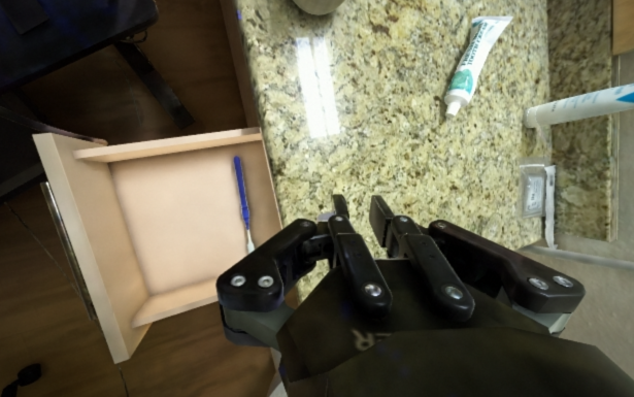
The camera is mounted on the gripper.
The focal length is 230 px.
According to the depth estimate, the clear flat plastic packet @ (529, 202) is 44.8 centimeters from the camera.
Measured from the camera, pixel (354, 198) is 34.1 centimeters away.
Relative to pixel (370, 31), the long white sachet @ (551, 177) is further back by 12.9 centimeters.
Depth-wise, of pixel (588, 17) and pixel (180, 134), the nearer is pixel (588, 17).
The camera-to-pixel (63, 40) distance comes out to 31.5 centimeters.
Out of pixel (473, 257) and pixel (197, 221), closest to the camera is pixel (473, 257).
